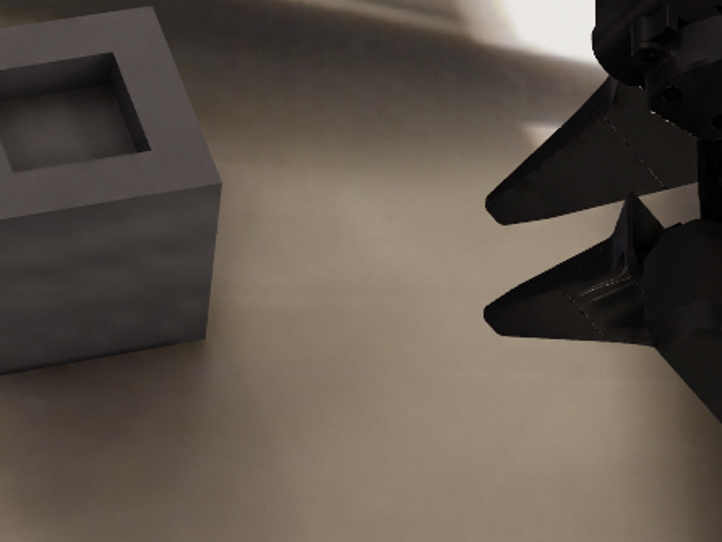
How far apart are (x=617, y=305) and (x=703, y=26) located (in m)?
0.109

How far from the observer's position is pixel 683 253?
1428 mm

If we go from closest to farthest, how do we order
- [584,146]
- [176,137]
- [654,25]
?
[654,25], [584,146], [176,137]

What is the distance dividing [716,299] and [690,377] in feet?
0.089

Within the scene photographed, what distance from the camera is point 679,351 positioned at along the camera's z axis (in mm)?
1419

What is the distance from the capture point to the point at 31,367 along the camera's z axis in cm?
173.0

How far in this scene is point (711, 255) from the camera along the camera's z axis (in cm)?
142.5

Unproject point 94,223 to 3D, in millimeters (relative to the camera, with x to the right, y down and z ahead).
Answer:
(-91, -16, 1685)

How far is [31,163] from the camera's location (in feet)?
5.612

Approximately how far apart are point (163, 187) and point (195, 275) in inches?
1.86

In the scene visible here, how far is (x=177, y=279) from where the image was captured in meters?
1.720

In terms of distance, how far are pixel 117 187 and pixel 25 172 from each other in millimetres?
32

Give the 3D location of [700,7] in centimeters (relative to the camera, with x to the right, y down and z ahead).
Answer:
(9.9, -7.7, 143.0)

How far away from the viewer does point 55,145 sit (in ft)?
5.635

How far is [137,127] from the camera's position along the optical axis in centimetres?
171.2

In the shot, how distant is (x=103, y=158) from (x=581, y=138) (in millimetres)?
248

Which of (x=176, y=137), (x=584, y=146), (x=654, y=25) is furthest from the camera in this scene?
(x=176, y=137)

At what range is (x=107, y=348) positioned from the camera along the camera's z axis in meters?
1.735

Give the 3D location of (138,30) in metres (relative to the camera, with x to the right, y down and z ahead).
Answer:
(-0.078, -0.085, 1.738)

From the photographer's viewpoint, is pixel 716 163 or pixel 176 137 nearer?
pixel 716 163

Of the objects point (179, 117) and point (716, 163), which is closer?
point (716, 163)

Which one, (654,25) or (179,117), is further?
(179,117)

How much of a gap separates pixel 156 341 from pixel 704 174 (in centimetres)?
32.9
